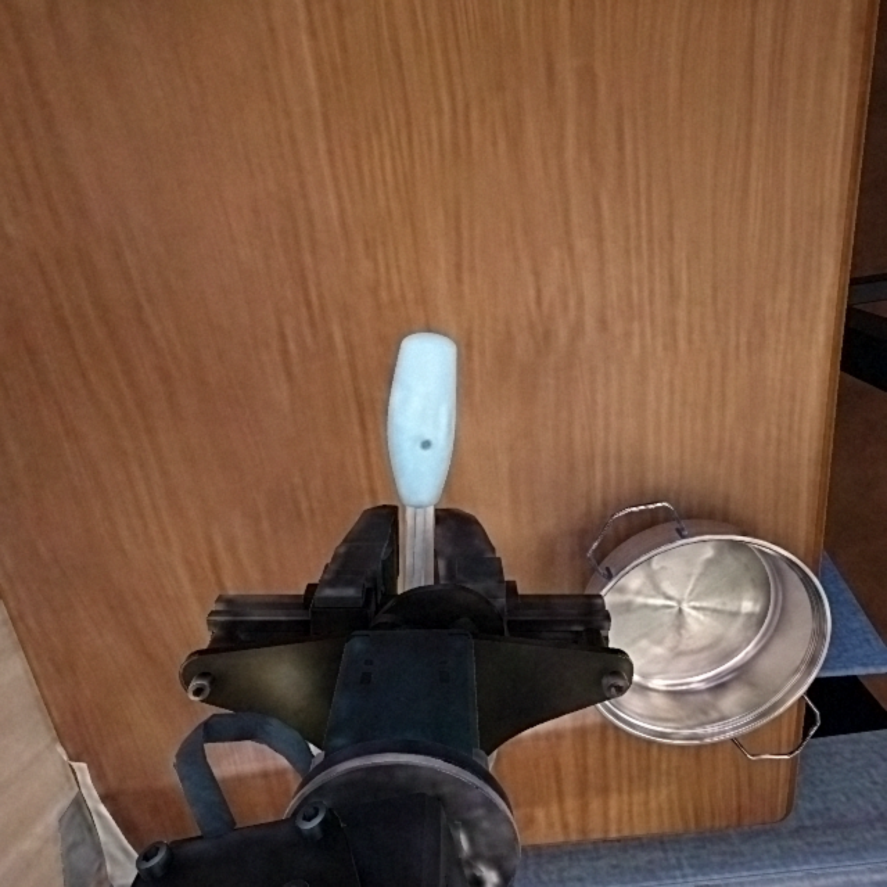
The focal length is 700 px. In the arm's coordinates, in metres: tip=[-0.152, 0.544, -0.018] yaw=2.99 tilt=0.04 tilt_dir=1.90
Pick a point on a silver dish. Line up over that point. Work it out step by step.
Silver dish: at (688, 624)
Going straight down, the gripper lands at: (420, 457)
Gap right in the picture ≈ 0.119 m
Gap up in the picture ≈ -0.081 m
Picture right, in the arm's axes = (cos(yaw), sin(yaw)) = (cos(2.99), sin(2.99)) = (-0.989, 0.151)
Picture up, in the arm's axes = (-sin(yaw), cos(yaw)) = (-0.151, -0.989)
Move = gap right × picture right + gap up × picture up = 0.119 × (-0.989, 0.151) + (-0.081) × (-0.151, -0.989) = (-0.105, 0.098) m
New position = tip + move = (-0.152, 0.544) + (-0.105, 0.098) = (-0.257, 0.642) m
Length of the move = √((-0.105)² + 0.098²) = 0.144 m
Already lined up (within 0.02 m)? 0.144 ≥ 0.02, so no
